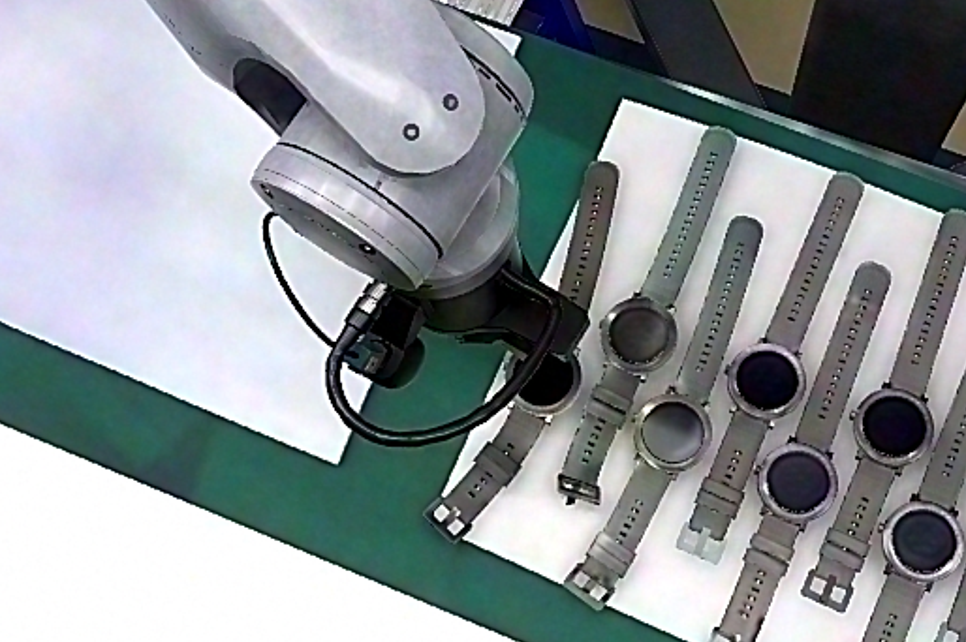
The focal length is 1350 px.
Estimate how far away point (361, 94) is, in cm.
47.2
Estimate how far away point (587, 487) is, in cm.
80.6
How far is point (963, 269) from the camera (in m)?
0.834
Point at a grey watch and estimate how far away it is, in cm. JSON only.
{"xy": [908, 532], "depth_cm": 78.1}
